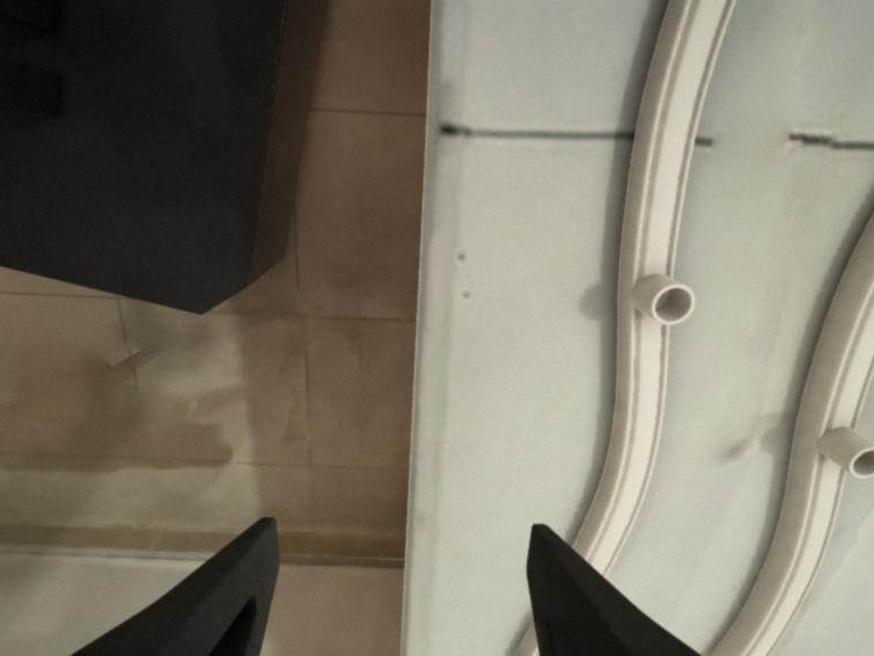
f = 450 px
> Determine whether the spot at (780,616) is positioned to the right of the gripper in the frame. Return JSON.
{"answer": true}
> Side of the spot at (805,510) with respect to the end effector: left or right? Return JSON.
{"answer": "right"}
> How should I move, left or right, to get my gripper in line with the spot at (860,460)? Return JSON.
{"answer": "right"}
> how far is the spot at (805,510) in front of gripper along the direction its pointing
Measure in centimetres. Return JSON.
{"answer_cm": 7.8}
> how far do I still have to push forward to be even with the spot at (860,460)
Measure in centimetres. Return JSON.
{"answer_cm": 7.0}
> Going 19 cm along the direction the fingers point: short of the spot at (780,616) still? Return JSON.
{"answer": false}
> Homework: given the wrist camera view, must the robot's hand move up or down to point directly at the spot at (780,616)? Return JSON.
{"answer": "down"}
